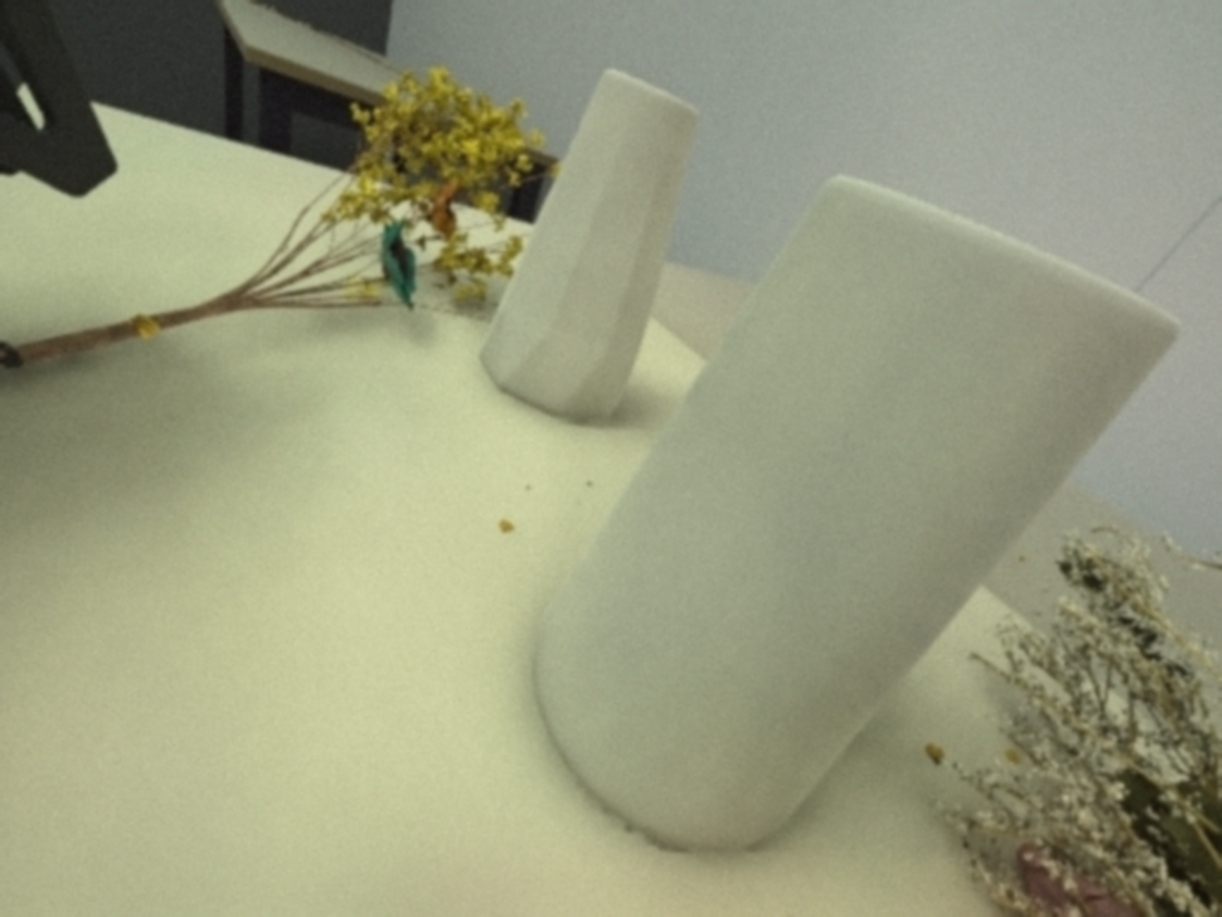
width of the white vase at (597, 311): 2.3 inches
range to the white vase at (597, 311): 9.1 inches
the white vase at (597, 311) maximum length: 5.3 inches
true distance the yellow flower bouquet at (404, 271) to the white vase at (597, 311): 4.0 inches
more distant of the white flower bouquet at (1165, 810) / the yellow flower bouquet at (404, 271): the yellow flower bouquet
